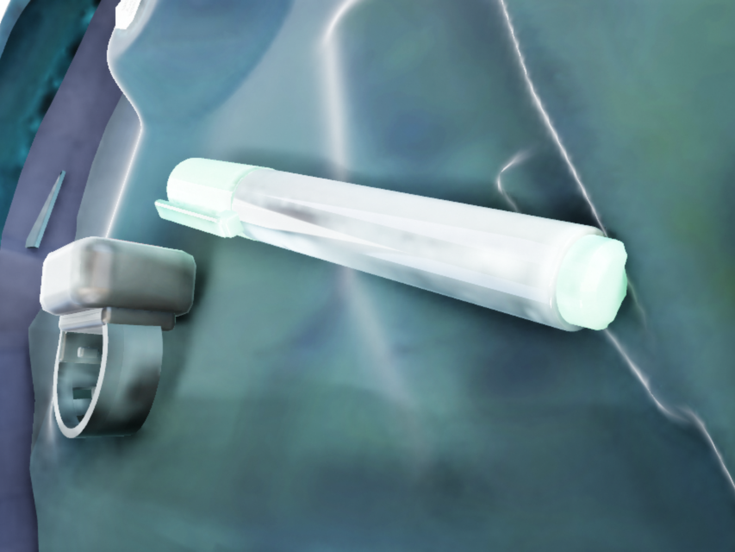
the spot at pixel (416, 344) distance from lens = 14 centimeters
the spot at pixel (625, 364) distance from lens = 12 centimeters
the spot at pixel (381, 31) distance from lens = 19 centimeters
